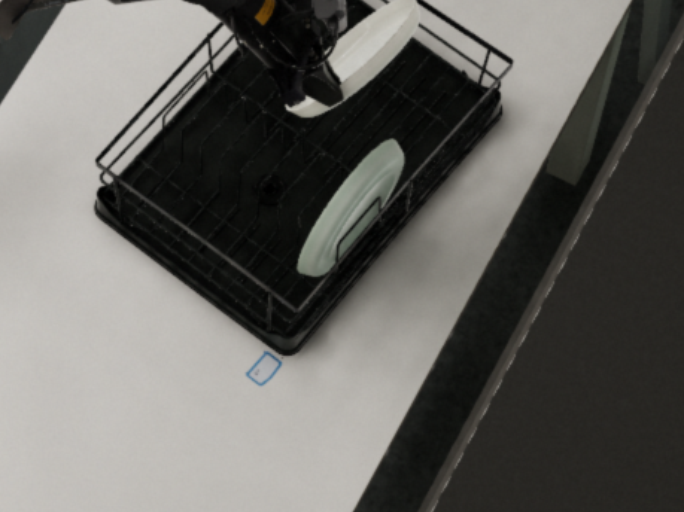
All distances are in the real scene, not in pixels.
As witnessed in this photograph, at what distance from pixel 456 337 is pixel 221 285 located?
2.842 ft

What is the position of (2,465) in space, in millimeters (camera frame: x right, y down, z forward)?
(-378, 233, 2859)

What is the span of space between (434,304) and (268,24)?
1.584 ft

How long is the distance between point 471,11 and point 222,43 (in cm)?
30.4

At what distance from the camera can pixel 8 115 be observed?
3.04 metres

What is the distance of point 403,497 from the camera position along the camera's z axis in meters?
3.65

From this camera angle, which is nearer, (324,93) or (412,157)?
(324,93)

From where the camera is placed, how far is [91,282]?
9.684 feet

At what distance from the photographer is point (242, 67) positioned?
3.06 metres

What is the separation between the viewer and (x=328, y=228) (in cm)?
280.6

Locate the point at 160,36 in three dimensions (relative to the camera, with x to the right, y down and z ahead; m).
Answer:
(-0.218, -0.264, 3.084)

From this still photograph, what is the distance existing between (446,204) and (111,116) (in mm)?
410

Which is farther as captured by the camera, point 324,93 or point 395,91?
point 395,91

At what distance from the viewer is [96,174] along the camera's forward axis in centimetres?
300.7

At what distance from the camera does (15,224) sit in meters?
2.98

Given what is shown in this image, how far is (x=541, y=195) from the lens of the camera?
3.85m

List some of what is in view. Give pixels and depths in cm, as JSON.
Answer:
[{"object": "pale green plate", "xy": [353, 201], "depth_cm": 280.5}, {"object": "black dish rack", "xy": [134, 224], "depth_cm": 295.2}]
